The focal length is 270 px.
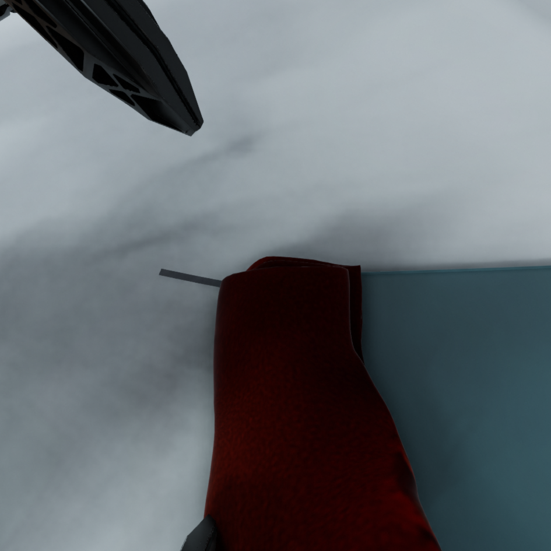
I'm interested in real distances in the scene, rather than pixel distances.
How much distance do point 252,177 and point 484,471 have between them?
21.1cm

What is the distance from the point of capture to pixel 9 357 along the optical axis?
15.2 centimetres

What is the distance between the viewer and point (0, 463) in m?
0.13

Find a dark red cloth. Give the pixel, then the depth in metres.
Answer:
(292, 428), 0.094 metres

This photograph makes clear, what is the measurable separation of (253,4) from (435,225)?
30.7 cm

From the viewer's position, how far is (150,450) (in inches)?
5.25

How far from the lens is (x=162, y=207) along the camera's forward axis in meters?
0.19

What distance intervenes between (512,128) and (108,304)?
0.33 meters

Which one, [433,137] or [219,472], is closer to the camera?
[219,472]

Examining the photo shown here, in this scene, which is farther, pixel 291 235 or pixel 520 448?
pixel 291 235

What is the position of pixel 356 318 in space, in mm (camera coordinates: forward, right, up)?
(128, 39, -20)

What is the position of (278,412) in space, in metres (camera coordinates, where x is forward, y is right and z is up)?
(0.097, 0.001, -0.049)

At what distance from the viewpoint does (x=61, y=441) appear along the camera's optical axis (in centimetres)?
13.5

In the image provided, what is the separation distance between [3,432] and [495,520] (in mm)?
232

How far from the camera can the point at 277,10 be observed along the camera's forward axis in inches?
11.48

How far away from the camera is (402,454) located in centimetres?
9.0

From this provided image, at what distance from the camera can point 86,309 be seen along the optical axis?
0.533ft

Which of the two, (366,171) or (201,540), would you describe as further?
(366,171)
